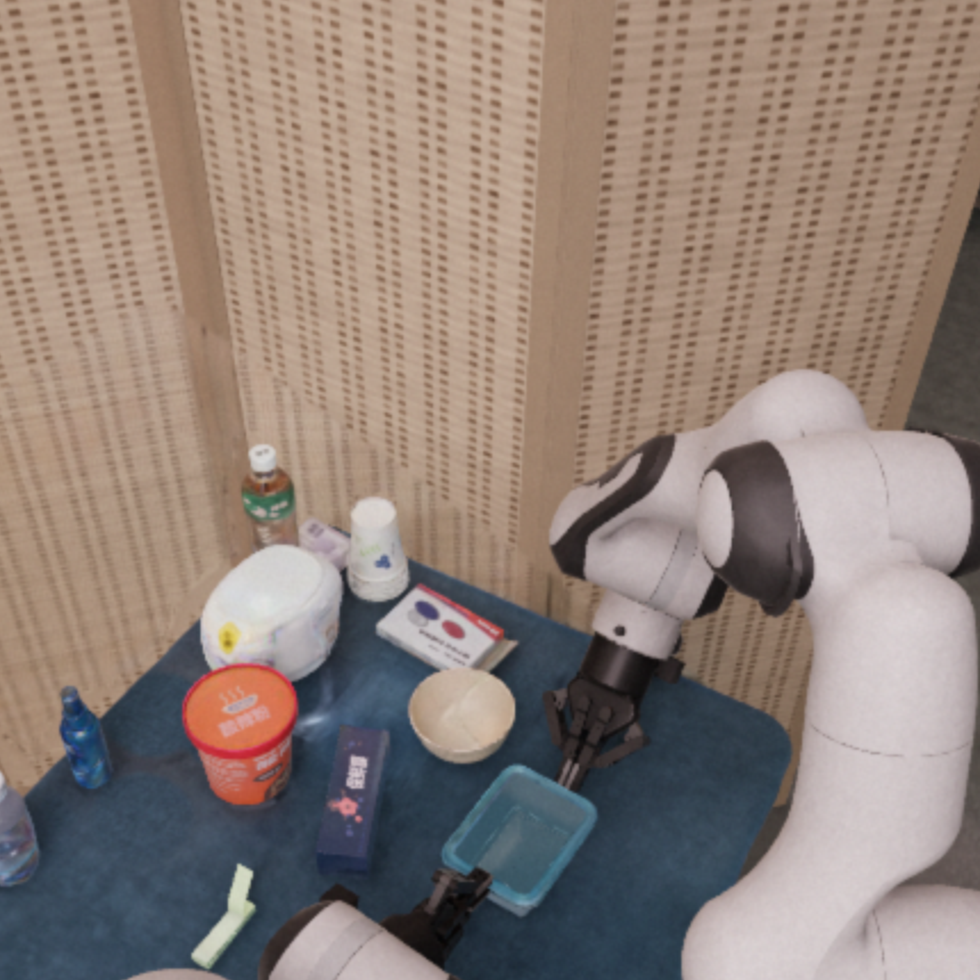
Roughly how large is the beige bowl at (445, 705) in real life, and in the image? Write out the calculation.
True size: about 11.6 cm
Edge pixels: (410, 715), (515, 715)
Apparent size = 515 - 410 = 105 px
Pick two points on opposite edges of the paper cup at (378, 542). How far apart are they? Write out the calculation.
True size: about 10.7 cm
Edge pixels: (378, 497), (378, 585)
Apparent size = 585 - 497 = 88 px
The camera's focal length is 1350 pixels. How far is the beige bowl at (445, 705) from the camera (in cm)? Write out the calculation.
Depth = focal length * true size / apparent size = 1350 * 11.6 / 105 = 149.1 cm
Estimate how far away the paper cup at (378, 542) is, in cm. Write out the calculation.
Depth = focal length * true size / apparent size = 1350 * 10.7 / 88 = 164.1 cm
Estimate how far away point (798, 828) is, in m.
0.918
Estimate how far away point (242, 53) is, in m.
1.494
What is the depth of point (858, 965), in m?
0.914
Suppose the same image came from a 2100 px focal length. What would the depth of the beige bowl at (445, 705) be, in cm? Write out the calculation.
Depth = focal length * true size / apparent size = 2100 * 11.6 / 105 = 232.0 cm
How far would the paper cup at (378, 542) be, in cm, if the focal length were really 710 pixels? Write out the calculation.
Depth = focal length * true size / apparent size = 710 * 10.7 / 88 = 86.3 cm
